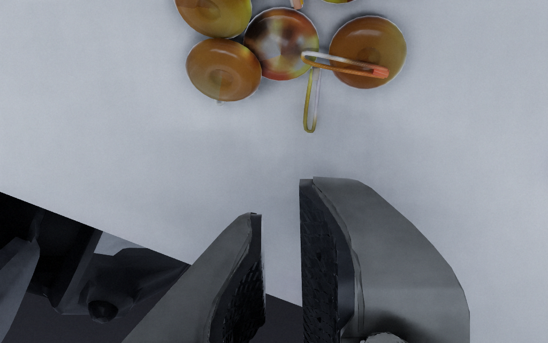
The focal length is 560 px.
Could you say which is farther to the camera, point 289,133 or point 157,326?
point 289,133

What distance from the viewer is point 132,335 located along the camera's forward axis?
99 millimetres

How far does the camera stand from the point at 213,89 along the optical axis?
0.479 ft

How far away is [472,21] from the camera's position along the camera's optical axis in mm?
143

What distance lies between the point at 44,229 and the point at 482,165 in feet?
2.86

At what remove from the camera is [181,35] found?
148 mm

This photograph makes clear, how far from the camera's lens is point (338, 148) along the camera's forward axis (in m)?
0.17

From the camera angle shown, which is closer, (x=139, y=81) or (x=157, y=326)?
(x=157, y=326)

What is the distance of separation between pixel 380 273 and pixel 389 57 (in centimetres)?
7.2

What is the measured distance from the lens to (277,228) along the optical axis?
0.624 ft

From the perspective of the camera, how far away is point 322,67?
141 millimetres

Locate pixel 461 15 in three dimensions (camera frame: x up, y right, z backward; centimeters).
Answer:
(3.9, 4.7, -14.2)

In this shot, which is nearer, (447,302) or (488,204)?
(447,302)

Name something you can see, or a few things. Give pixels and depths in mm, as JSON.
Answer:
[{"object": "orange-brown button", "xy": [238, 79], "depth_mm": 142}]

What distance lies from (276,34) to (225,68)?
0.01 metres

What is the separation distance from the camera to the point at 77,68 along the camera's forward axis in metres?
0.15

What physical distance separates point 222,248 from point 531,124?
102 millimetres

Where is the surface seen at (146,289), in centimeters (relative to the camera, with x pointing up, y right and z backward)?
(-17.4, -18.8, -83.0)
